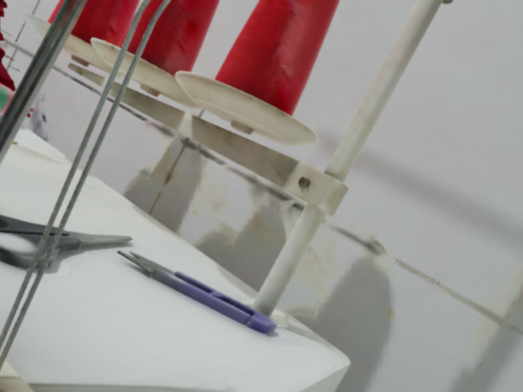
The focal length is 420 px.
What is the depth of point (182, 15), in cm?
36.9
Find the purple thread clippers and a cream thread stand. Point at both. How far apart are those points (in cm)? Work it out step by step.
Purple thread clippers: pixel (160, 275), depth ≈ 26.6 cm
Cream thread stand: pixel (330, 186), depth ≈ 28.8 cm
Gap in the image plane ≈ 12.6 cm
Depth gap = 28.8 - 26.6 = 2.2 cm
Distance = sqrt(gap in the image plane^2 + depth gap^2) = sqrt(12.6^2 + 2.2^2) = 12.8 cm
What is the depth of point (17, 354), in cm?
13.9
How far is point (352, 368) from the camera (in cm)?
45.3
